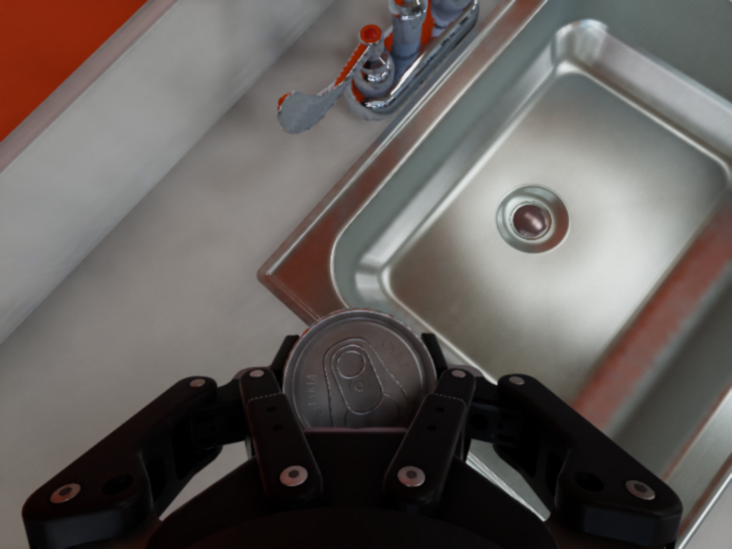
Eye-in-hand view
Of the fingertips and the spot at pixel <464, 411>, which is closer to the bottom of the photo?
The spot at pixel <464, 411>.

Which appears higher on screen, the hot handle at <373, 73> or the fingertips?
The hot handle at <373, 73>.

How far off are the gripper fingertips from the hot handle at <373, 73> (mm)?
229 millimetres.

